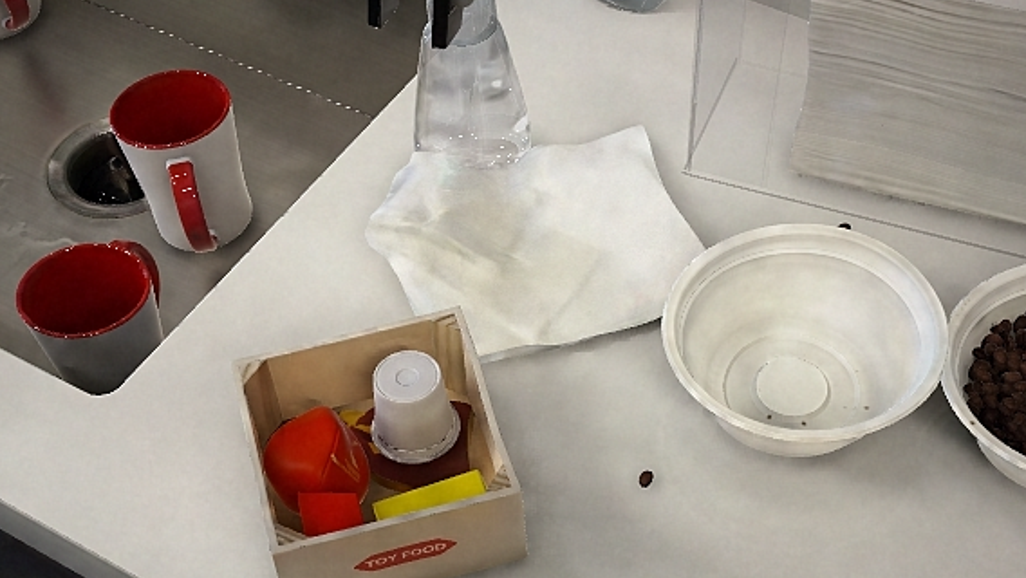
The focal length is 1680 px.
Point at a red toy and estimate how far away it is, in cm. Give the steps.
Pixel: (342, 461)
Edges: (274, 490), (359, 442)
Apparent size = sqrt((359 - 274)^2 + (490 - 442)^2) = 98 px
Real size ≈ 5.5 cm
Depth = focal length * real size / apparent size = 1680 * 5.5 / 98 = 94.3 cm
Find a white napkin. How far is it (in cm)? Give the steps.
Pixel: (566, 266)
Edges: (392, 267), (682, 216)
Apparent size = sqrt((682 - 392)^2 + (267 - 216)^2) = 294 px
Real size ≈ 17.9 cm
Depth = focal length * real size / apparent size = 1680 * 17.9 / 294 = 102.3 cm
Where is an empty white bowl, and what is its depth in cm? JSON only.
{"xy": [793, 365], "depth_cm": 96.8}
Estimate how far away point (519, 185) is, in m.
1.057
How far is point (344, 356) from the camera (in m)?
0.934
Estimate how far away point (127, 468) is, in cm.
95.8
